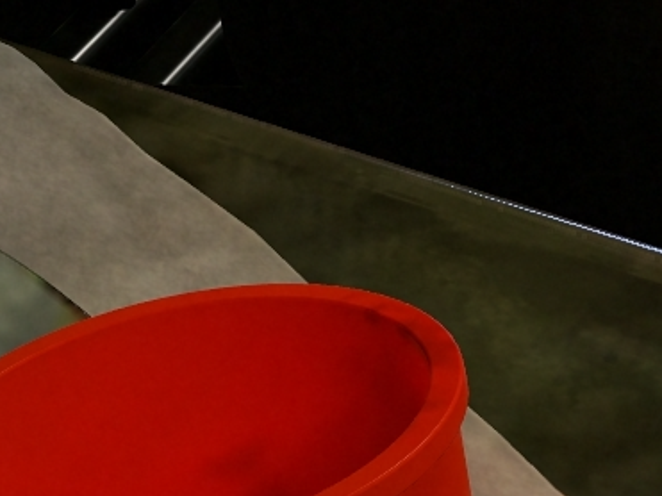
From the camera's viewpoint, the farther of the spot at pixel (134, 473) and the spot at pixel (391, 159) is the spot at pixel (391, 159).
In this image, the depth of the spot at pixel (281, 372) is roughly 0.407 m.
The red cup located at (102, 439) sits 0.409 m from the camera.
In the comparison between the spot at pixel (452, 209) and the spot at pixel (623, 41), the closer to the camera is the spot at pixel (452, 209).
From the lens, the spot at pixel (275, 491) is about 0.414 m away.
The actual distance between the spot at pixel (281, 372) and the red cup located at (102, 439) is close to 0.021 m.
